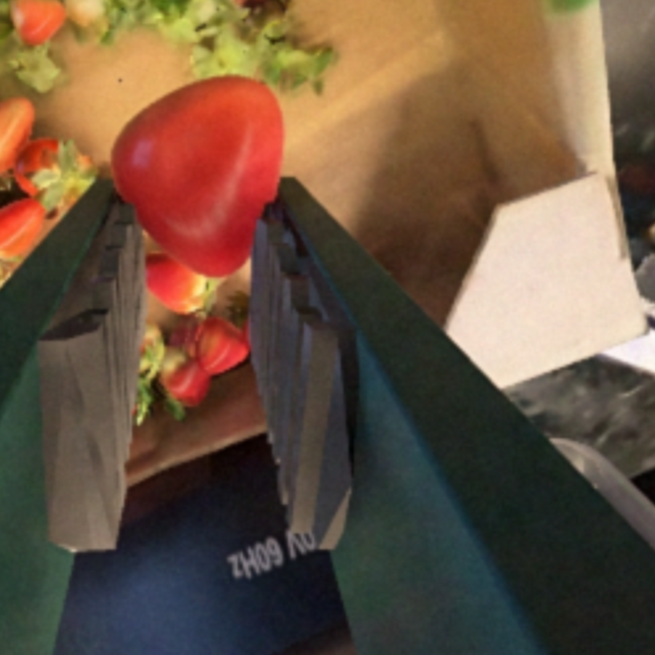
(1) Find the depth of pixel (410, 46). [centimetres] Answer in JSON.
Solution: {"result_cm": 18.5}
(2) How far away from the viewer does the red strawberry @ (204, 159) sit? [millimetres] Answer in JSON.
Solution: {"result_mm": 53}
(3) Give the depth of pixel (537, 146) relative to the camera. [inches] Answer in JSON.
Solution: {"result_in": 6.9}
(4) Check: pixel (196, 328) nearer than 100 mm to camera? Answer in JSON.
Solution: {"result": false}
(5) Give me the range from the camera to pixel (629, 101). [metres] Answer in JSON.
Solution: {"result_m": 0.243}
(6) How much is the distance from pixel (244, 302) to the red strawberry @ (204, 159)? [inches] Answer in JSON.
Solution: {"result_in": 6.8}
